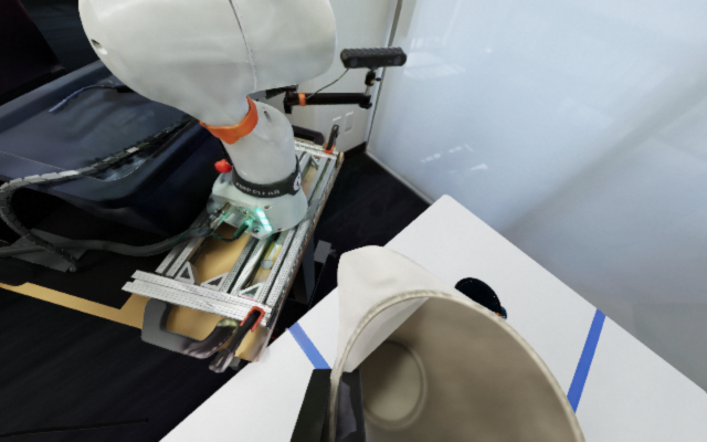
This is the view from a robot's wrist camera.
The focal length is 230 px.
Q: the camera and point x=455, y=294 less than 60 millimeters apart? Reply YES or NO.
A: NO.
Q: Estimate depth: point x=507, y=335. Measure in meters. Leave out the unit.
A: 0.086
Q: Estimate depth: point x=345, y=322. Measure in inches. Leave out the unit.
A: 3.3
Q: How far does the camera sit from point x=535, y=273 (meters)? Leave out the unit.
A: 0.642
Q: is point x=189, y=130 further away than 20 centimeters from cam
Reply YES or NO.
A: YES.
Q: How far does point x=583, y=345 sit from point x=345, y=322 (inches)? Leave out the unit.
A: 30.5
